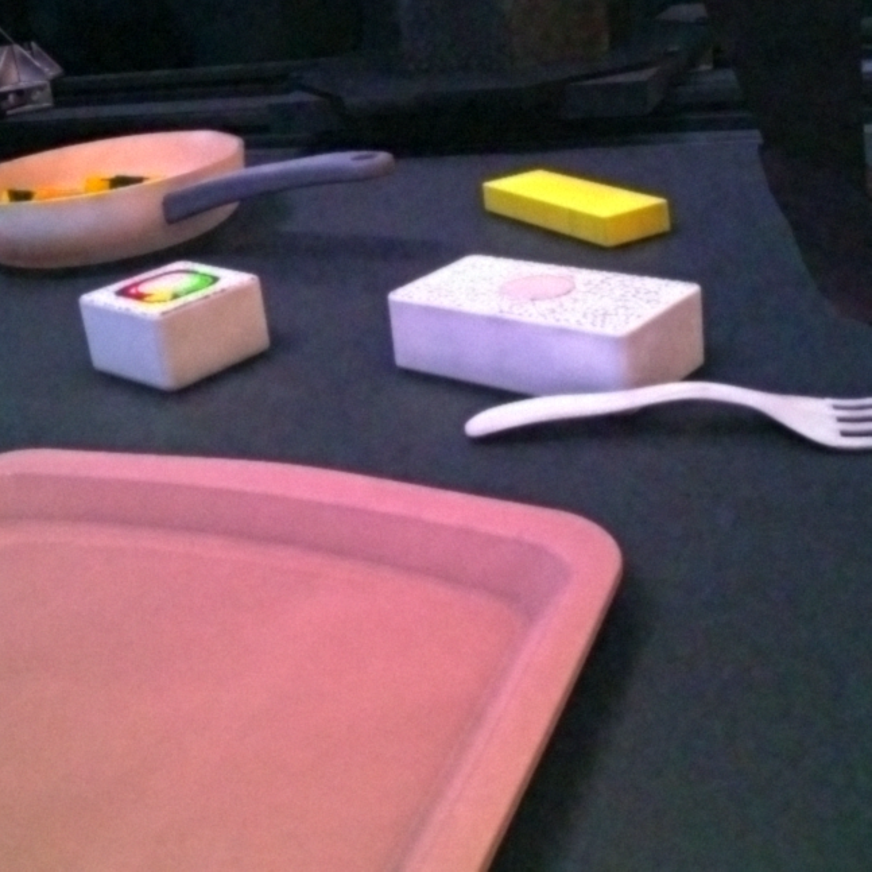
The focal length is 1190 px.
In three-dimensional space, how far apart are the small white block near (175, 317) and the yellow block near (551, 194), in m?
0.164 meters.
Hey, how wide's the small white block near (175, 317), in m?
0.051 meters.
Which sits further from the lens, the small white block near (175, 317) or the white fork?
The small white block.
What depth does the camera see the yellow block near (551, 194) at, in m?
0.418 meters.
